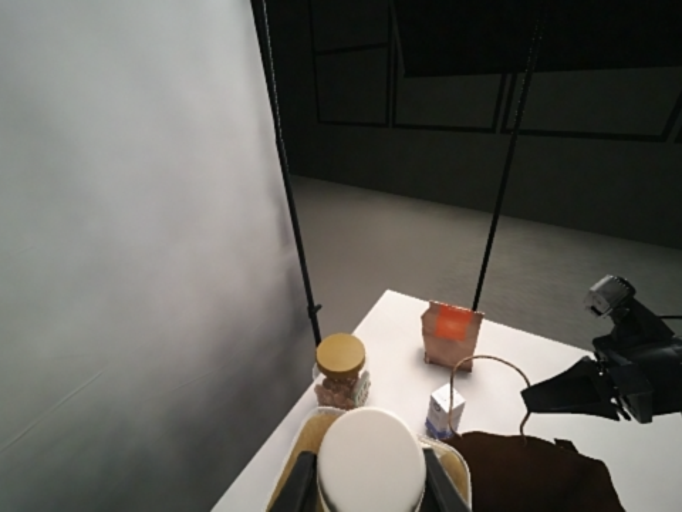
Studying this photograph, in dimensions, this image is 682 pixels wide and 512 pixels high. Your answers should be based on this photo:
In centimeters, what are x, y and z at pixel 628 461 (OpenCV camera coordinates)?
(51.4, 36.6, 47.2)

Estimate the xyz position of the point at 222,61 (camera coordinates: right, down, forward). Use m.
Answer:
(-0.238, -0.396, 0.603)

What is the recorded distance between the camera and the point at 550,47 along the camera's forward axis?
37.33 inches

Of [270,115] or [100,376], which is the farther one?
[270,115]

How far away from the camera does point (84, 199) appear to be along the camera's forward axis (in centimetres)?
47.6

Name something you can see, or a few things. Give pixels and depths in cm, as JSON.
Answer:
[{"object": "clear jar", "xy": [333, 354], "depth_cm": 53.0}, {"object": "brown package", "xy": [442, 342], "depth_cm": 64.2}]

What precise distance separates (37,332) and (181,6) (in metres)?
0.585

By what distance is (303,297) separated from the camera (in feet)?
3.366

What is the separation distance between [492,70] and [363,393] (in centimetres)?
122.1

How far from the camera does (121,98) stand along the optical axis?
487 millimetres

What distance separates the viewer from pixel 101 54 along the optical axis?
45.5 cm

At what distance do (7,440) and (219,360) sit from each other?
367 millimetres

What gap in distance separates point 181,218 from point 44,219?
19.6cm

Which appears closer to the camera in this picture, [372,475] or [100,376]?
[372,475]

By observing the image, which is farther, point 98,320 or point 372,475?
point 98,320

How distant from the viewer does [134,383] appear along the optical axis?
60.9 cm

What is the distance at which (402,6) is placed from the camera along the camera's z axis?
1009 mm

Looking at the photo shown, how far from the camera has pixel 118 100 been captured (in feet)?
1.589
